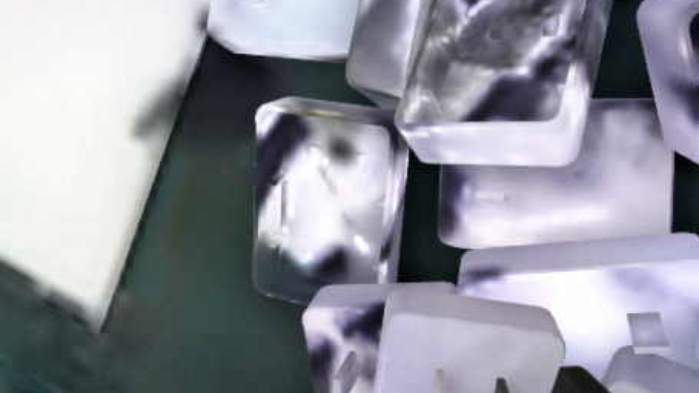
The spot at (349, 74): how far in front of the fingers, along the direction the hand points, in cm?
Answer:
8.2 centimetres
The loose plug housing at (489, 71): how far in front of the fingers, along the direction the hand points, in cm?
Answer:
8.6 centimetres
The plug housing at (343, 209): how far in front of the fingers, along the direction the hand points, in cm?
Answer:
8.4 centimetres
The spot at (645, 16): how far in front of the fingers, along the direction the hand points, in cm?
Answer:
6.8 centimetres
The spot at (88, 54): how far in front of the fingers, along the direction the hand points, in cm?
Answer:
15.1 centimetres
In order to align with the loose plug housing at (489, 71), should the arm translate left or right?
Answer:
right
